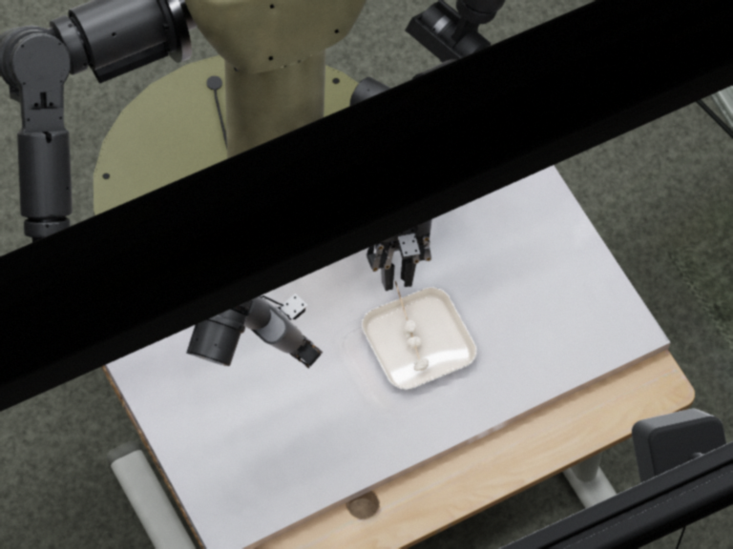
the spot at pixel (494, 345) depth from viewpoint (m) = 4.16
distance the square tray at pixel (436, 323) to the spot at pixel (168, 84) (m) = 0.79
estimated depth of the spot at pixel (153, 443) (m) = 4.06
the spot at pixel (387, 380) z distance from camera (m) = 4.13
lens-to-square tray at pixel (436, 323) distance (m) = 4.17
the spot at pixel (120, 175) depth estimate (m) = 4.57
